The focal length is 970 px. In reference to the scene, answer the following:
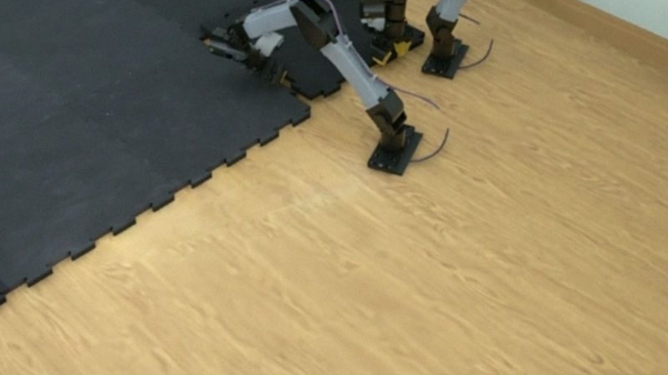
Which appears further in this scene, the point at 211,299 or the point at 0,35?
the point at 0,35

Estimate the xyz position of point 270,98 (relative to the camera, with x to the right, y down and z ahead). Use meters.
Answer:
(-0.175, -0.244, 2.663)

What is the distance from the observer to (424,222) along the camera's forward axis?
233.3cm

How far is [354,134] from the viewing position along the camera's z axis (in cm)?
258.1

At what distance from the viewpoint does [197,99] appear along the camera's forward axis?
265.1 cm

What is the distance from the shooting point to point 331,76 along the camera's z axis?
8.980ft

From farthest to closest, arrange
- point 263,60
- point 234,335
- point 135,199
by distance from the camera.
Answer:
point 263,60
point 135,199
point 234,335

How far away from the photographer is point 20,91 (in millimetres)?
2659

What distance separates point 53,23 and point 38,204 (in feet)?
2.724

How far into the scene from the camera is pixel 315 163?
8.161 ft

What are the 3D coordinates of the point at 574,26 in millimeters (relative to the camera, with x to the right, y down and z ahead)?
(738, -496, 3014)

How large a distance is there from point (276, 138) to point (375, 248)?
0.474 metres

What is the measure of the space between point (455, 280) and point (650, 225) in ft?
1.707

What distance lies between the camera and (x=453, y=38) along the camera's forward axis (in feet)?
9.092

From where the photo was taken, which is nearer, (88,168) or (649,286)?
(649,286)

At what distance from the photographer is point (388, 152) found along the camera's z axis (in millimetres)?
2502

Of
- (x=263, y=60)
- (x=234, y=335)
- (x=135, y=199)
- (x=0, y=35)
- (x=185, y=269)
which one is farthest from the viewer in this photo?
(x=0, y=35)

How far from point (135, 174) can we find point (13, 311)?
0.487 meters

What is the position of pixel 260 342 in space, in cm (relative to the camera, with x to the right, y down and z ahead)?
(-15.6, 32.7, 204.1)

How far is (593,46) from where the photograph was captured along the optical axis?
293.2 cm

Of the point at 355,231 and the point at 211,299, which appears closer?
the point at 211,299

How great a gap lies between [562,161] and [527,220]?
10.09 inches

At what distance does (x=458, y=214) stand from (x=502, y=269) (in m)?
0.198
